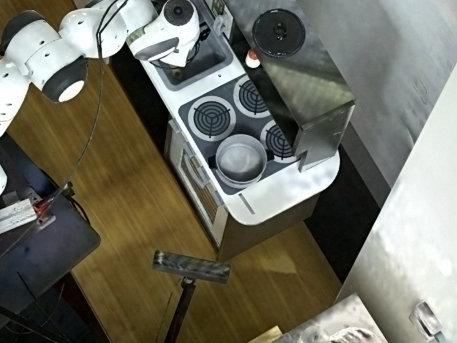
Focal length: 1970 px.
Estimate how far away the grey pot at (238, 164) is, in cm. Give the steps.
True size ≈ 13.0 cm
Edges: (223, 182), (256, 139)
Size in the image = √((256 − 223)² + (182 − 139)²) = 54 px
Distance = focal length × true size ÷ size in the image = 1970 × 13.0 ÷ 54 = 474.3 cm
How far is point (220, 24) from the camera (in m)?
4.558
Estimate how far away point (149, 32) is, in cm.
453.9
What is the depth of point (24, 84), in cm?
421.3
